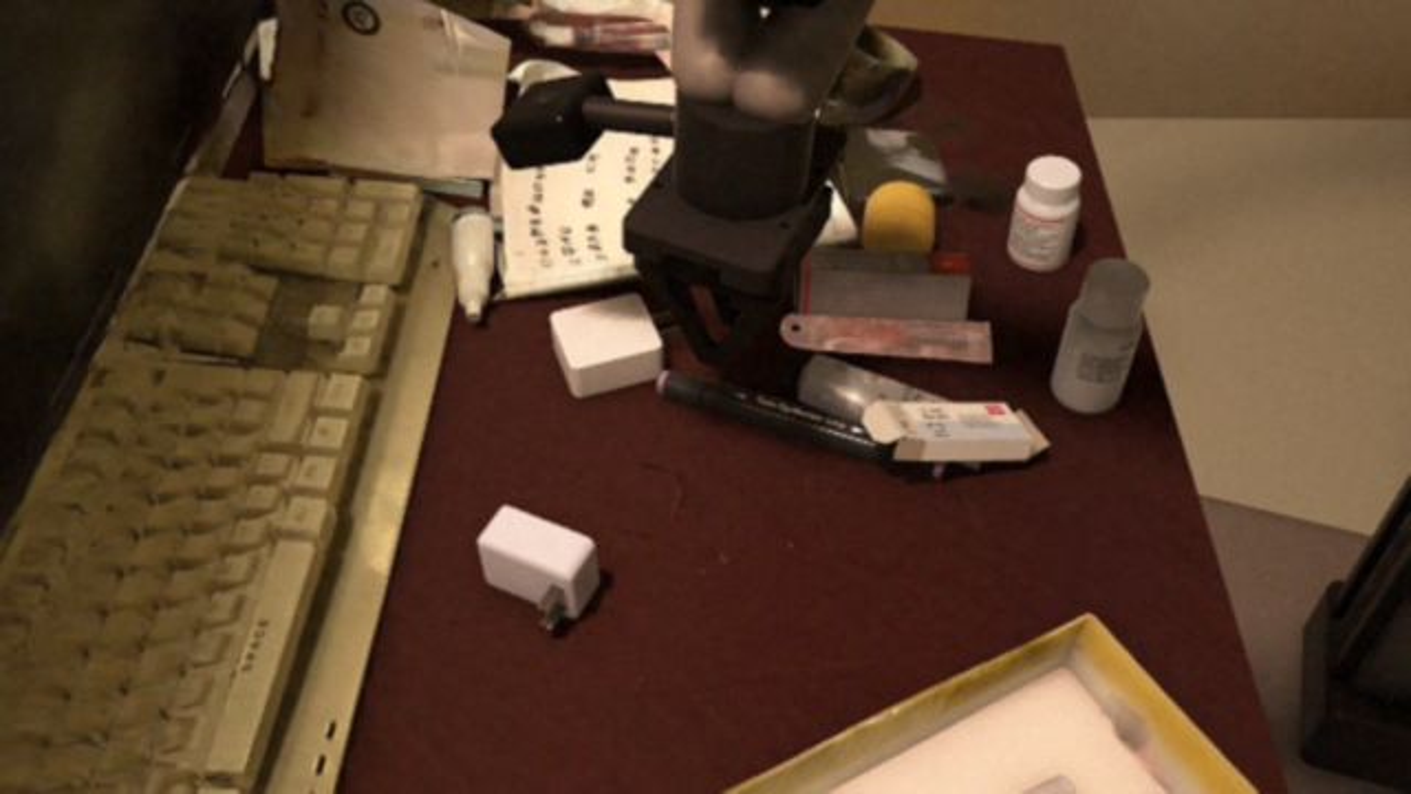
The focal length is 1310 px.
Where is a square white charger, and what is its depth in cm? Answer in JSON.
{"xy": [587, 345], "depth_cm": 66.2}
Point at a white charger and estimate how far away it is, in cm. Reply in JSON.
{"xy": [523, 559], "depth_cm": 55.7}
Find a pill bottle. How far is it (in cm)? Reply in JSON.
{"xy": [1101, 316], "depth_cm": 61.5}
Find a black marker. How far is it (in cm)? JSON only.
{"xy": [719, 393], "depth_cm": 65.0}
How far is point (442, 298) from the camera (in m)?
0.707
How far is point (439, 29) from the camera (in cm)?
82.7
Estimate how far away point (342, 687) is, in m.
0.543
